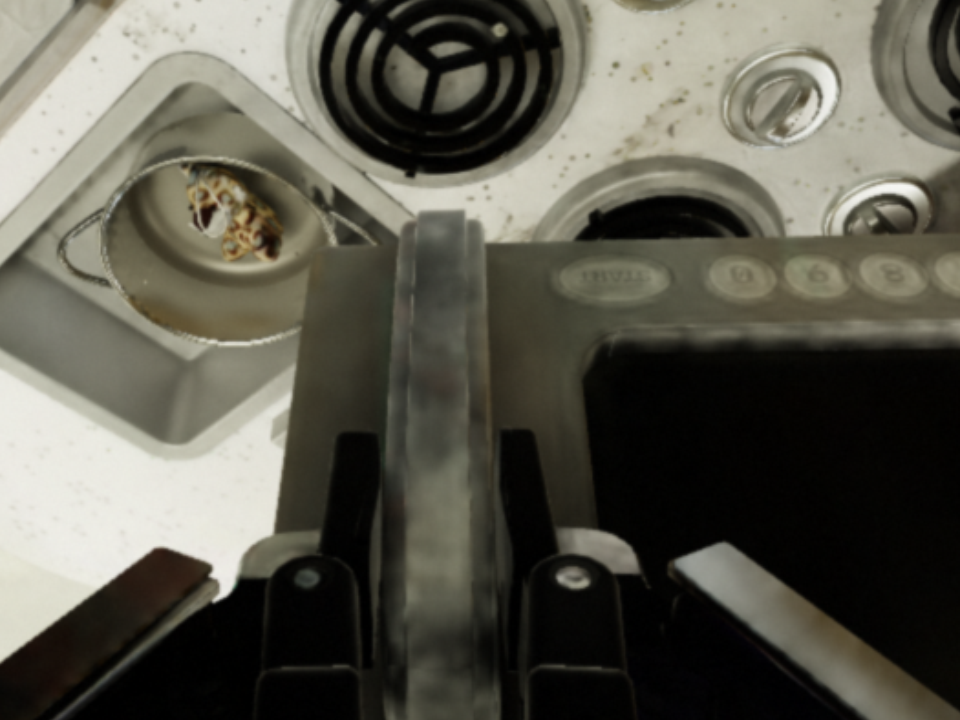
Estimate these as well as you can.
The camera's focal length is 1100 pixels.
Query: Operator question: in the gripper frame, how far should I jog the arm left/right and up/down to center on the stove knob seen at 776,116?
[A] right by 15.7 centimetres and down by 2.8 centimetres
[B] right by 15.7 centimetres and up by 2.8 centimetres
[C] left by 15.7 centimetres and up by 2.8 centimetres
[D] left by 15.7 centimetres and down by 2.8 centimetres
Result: A
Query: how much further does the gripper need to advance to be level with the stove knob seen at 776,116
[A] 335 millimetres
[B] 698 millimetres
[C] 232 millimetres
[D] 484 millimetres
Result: A
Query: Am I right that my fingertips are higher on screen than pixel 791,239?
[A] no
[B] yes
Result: A
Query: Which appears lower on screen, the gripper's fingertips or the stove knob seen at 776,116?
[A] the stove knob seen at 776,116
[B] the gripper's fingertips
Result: B
